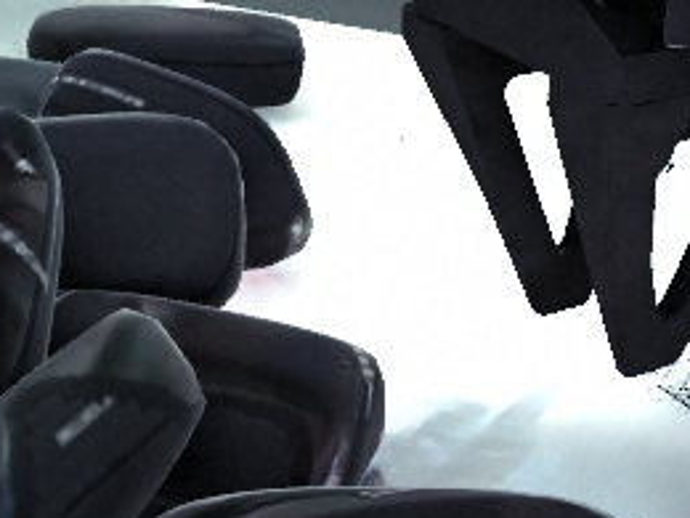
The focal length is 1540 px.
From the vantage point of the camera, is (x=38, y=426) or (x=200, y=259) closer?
(x=38, y=426)

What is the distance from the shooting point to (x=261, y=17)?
2.603ft

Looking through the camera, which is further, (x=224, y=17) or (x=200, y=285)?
(x=224, y=17)

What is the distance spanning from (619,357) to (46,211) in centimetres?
17.9

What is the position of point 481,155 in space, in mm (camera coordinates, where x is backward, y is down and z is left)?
(-333, -22, -29)

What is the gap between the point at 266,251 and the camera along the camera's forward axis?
22.61 inches

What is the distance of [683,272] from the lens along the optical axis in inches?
12.97

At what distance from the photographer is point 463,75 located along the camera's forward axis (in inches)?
12.73

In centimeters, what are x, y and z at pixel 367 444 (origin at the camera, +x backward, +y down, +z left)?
(-44.1, 5.3, -0.6)

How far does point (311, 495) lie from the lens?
368mm

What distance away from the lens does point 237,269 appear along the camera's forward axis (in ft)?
1.631

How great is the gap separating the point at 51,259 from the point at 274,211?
14.6 centimetres

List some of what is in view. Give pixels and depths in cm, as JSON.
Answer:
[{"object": "black pouch", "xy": [46, 490], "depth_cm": 33.4}]

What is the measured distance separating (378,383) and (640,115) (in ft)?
0.625

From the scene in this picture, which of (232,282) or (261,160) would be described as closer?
(232,282)

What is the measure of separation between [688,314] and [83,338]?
0.467 ft

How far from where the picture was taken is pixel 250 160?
0.557m

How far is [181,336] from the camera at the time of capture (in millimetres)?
451
